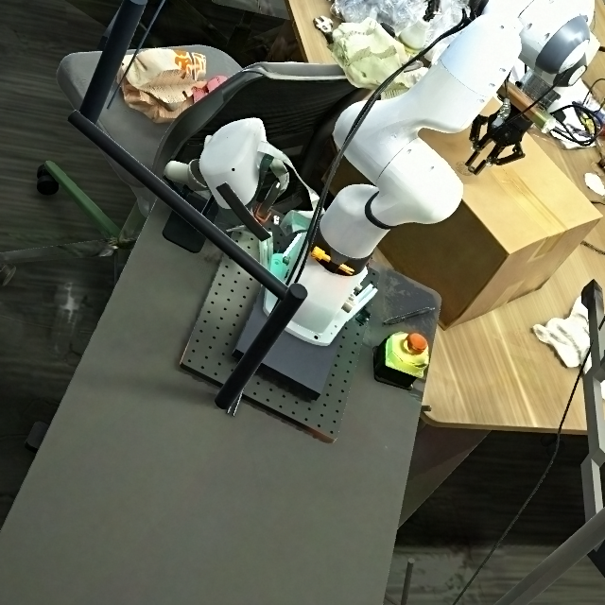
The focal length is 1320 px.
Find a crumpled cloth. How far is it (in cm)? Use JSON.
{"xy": [369, 41], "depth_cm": 273.8}
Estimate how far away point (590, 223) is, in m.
2.92
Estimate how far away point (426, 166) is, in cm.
220.8
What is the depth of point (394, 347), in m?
2.45
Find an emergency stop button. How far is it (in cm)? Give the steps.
Location: (406, 361)
Edges: (400, 332), (400, 388)
Size in the image = 388 - 332 = 56 px
Actual size ~ 10.6 cm
Depth = focal length * actual size / size in the image = 1320 * 10.6 / 56 = 249.9 cm
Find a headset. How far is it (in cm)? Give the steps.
Location: (238, 148)
Edges: (220, 211), (289, 159)
Size in the image = sqrt((289 - 220)**2 + (211 - 159)**2) = 86 px
Actual size ~ 15.7 cm
Depth = focal length * actual size / size in the image = 1320 * 15.7 / 86 = 241.0 cm
